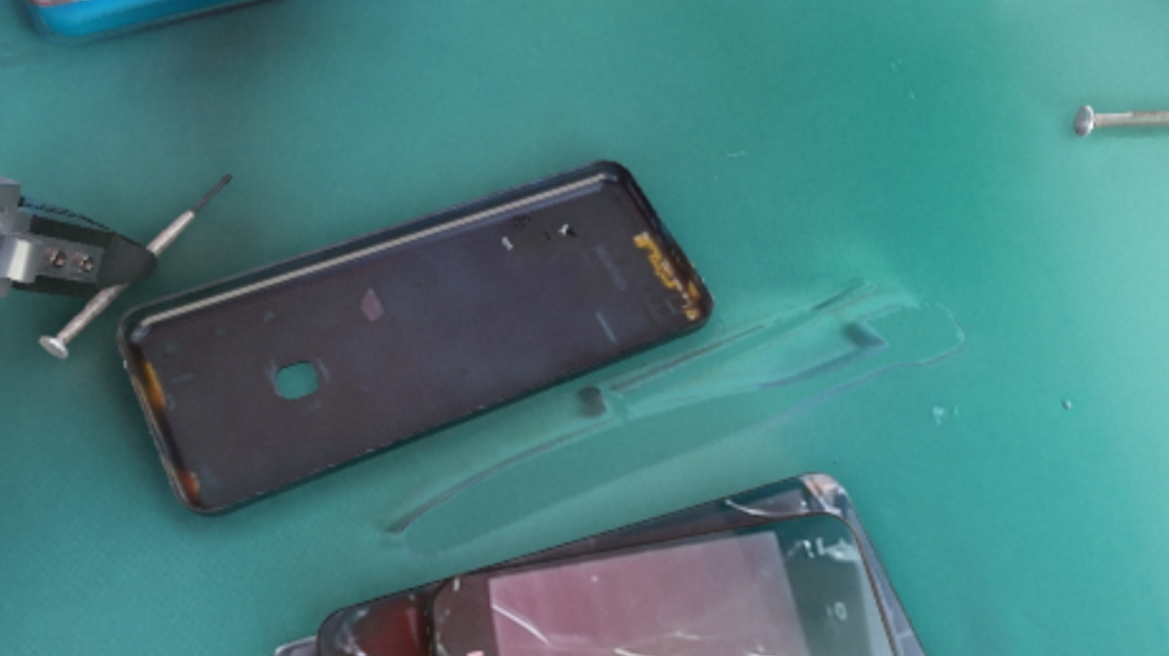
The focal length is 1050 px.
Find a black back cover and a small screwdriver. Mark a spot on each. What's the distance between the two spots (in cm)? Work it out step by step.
Black back cover: pixel (362, 316), depth: about 33.4 cm
Small screwdriver: pixel (1157, 117), depth: about 41.7 cm
Gap across the image: about 30.0 cm
Depth gap = 41.7 - 33.4 = 8.3 cm
Total distance = sqrt(gap across the image^2 + depth gap^2) = sqrt(30.0^2 + 8.3^2) = 31.1 cm
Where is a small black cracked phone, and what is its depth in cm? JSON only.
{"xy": [814, 637], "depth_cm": 27.4}
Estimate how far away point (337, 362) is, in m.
0.325
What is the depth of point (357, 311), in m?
0.334
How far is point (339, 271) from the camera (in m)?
0.340
